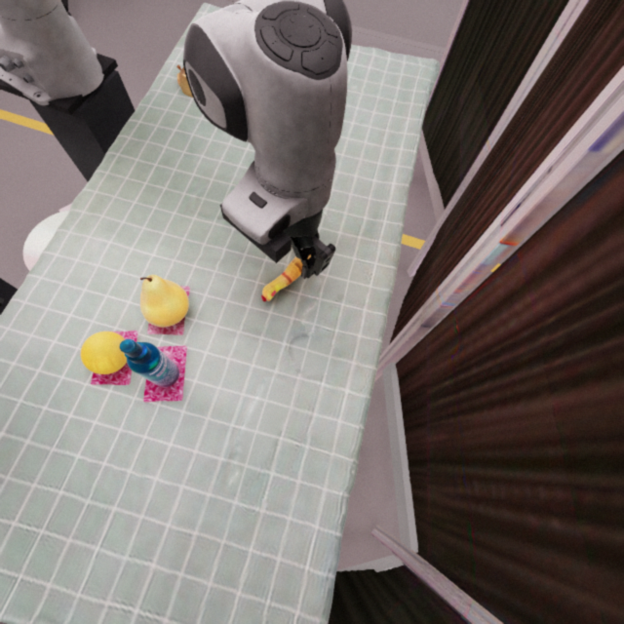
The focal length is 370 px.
Can you measure the spot at x=5, y=82 to the yellow rubber chicken toy near x=289, y=274?
a) 49.3 cm
b) 74.6 cm
c) 113.0 cm
d) 171.1 cm
=> b)
Distance from camera to the yellow rubber chicken toy near x=289, y=274 minus distance to the blue spray bottle near x=165, y=371: what is it?
a) 5.1 cm
b) 11.0 cm
=> b)
Now find how far the spot at x=97, y=359 is from the blue spray bottle near x=165, y=371.
a) 9.8 cm
b) 38.1 cm
c) 19.3 cm
=> a)
Please compute the straight-line distance between the spot at x=159, y=295 and the yellow ball near x=98, y=350.
a) 11.0 cm
b) 17.7 cm
=> a)
I need to know: is the yellow ball near x=98, y=350 nearer the camera than the spot at x=5, y=82 is?
a) No
b) Yes
=> b)
